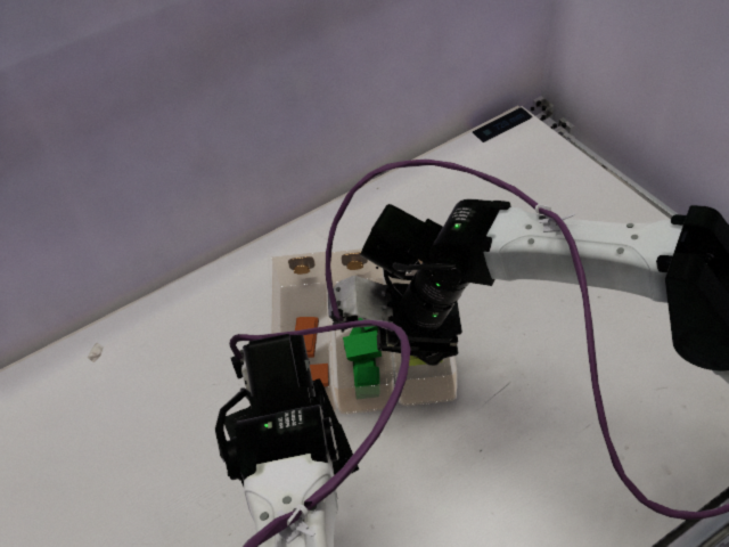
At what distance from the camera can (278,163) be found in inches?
48.47

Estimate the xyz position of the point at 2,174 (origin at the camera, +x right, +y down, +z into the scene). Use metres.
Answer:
(-0.446, -0.122, 0.984)

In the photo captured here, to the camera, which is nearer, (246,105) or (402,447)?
(402,447)

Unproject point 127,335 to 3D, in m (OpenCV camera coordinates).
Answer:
(-0.354, 0.093, 1.190)

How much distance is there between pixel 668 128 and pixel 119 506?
977mm

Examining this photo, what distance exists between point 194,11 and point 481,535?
72.8cm

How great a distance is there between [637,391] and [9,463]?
0.843 meters

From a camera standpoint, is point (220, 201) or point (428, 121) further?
point (428, 121)

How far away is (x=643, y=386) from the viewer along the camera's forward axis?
106.1 centimetres

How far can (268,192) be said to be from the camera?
1.257 m

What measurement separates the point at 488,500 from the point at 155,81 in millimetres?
673

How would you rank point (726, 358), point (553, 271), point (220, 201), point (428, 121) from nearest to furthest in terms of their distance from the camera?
point (726, 358) < point (553, 271) < point (220, 201) < point (428, 121)

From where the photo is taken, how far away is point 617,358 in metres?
1.092

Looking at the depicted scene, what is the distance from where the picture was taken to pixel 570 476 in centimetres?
99.0

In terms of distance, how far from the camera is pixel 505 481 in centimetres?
99.3

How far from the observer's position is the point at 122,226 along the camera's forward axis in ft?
3.735

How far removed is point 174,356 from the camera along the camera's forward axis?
45.61 inches
